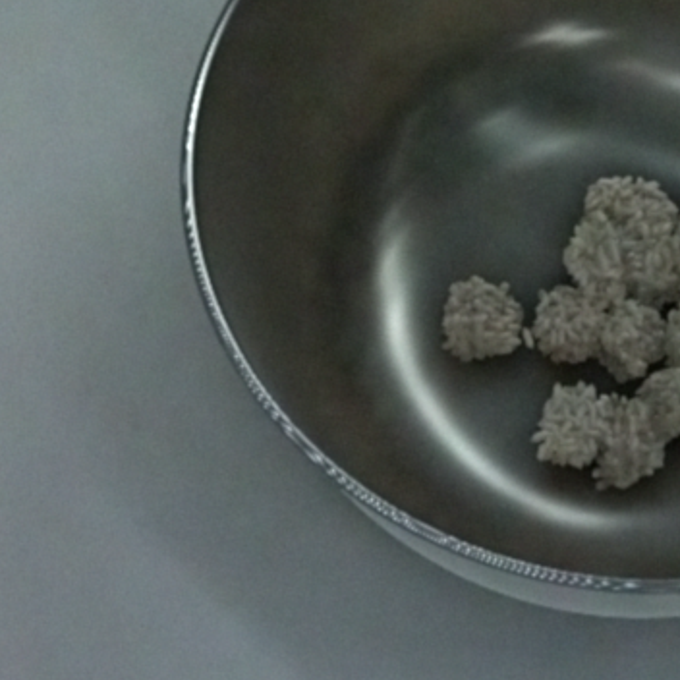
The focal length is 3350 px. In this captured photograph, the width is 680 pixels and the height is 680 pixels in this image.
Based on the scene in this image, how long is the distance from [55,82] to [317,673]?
186 millimetres

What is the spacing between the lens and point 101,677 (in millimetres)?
834

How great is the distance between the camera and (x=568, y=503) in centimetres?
84.8

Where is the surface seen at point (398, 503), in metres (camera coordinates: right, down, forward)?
(0.015, 0.040, 0.834)

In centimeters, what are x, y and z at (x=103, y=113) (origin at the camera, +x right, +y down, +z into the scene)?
(-6.4, -6.1, 90.7)

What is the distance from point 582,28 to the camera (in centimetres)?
89.1

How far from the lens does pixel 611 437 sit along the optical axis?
0.839m

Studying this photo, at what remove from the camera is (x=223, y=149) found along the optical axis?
816 mm

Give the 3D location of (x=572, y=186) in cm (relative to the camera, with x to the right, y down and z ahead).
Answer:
(6.2, -4.1, 89.0)

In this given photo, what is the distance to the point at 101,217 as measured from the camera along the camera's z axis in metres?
0.892

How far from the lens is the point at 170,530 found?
85.1 cm

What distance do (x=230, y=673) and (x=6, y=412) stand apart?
93 millimetres

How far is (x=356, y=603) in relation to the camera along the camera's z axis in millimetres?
840

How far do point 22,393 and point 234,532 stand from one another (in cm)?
6.8

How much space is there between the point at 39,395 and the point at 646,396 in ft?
0.513

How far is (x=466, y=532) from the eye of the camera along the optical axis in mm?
837
